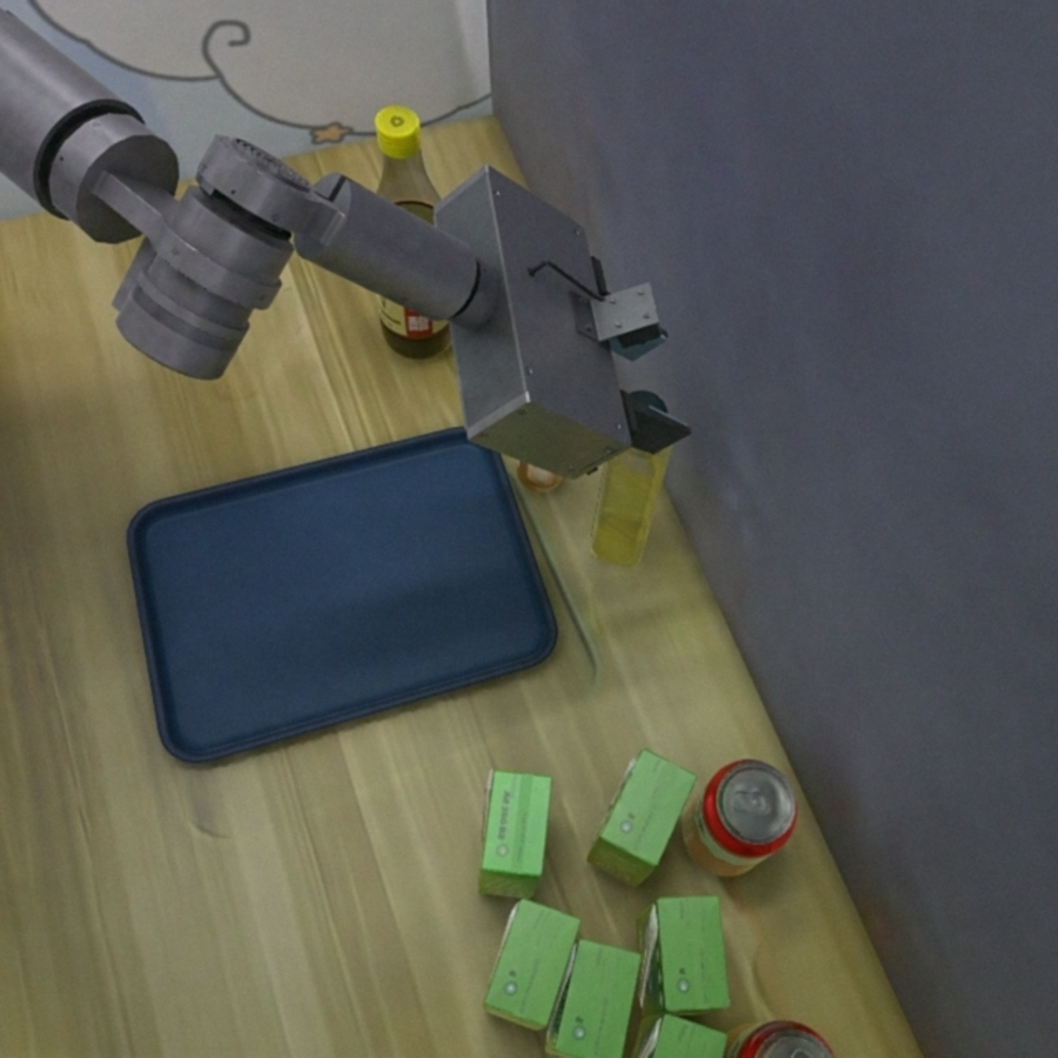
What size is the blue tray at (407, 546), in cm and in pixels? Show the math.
Actual span ≈ 29.9 cm
Opposite edges: (143, 642), (527, 532)
Span in the image = √((527 − 143)² + (642 − 532)²) = 399 px
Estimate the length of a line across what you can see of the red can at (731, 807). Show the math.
Actual span ≈ 5.9 cm
Opposite edges: (710, 778), (767, 857)
Span in the image = √((767 − 710)² + (857 − 778)²) = 97 px
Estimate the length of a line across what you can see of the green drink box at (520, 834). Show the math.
Actual span ≈ 4.1 cm
Opposite edges: (482, 831), (545, 837)
Span in the image = √((545 − 482)² + (837 − 831)²) = 63 px
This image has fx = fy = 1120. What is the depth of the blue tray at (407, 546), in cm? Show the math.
Distance from the camera = focal length × actual span ÷ span in the image = 1120 × 29.9 ÷ 399 = 83.9 cm
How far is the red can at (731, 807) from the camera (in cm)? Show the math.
Distance from the camera = focal length × actual span ÷ span in the image = 1120 × 5.9 ÷ 97 = 68.1 cm
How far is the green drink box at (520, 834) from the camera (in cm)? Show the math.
Distance from the camera = focal length × actual span ÷ span in the image = 1120 × 4.1 ÷ 63 = 72.9 cm
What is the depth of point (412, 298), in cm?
54.3
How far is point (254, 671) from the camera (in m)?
0.830
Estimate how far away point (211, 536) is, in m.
0.874
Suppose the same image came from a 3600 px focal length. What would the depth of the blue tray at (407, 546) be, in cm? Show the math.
Distance from the camera = focal length × actual span ÷ span in the image = 3600 × 29.9 ÷ 399 = 269.8 cm
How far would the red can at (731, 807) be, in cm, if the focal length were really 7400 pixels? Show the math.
Distance from the camera = focal length × actual span ÷ span in the image = 7400 × 5.9 ÷ 97 = 450.1 cm
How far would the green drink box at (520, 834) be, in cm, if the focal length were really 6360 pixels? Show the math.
Distance from the camera = focal length × actual span ÷ span in the image = 6360 × 4.1 ÷ 63 = 413.9 cm
